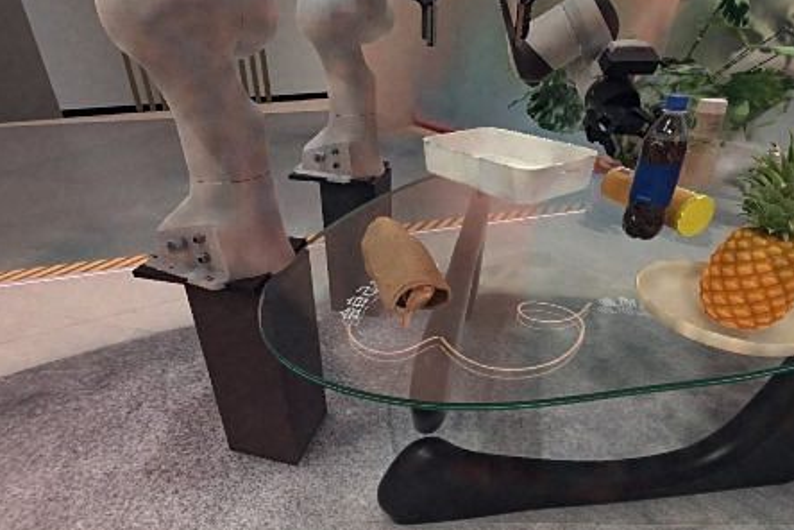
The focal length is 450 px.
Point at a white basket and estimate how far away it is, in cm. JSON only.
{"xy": [528, 160], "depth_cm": 114.6}
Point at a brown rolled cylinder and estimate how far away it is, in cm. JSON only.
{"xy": [408, 276], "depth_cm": 55.8}
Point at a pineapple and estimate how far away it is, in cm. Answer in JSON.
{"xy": [743, 280], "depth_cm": 49.5}
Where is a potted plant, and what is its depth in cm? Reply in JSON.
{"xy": [741, 92], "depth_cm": 154.7}
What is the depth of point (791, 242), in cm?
47.6
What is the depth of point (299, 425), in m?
0.810
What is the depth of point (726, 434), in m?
0.740
